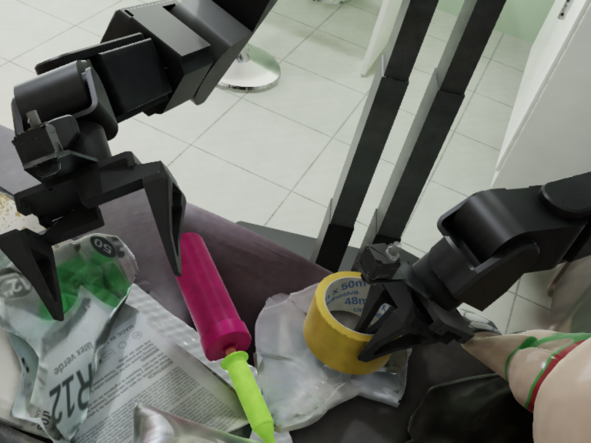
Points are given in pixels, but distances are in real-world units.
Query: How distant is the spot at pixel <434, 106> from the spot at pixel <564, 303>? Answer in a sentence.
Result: The straight-line distance between the spot at pixel <564, 303> and the spot at pixel <434, 106> is 1.121 m.
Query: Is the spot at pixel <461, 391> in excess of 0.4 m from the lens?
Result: yes
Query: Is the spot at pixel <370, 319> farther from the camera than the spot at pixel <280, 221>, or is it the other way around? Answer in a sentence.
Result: As for the spot at pixel <370, 319> and the spot at pixel <280, 221>, the farther away is the spot at pixel <280, 221>.
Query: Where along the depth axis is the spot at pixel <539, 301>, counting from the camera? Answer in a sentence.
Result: The spot at pixel <539, 301> is at a depth of 2.211 m.
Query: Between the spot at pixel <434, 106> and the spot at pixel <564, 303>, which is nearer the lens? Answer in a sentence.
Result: Looking at the spot at pixel <564, 303> and the spot at pixel <434, 106>, the camera sits closer to the spot at pixel <434, 106>.
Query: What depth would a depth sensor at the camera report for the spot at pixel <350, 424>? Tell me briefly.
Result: The spot at pixel <350, 424> sits 0.709 m from the camera.
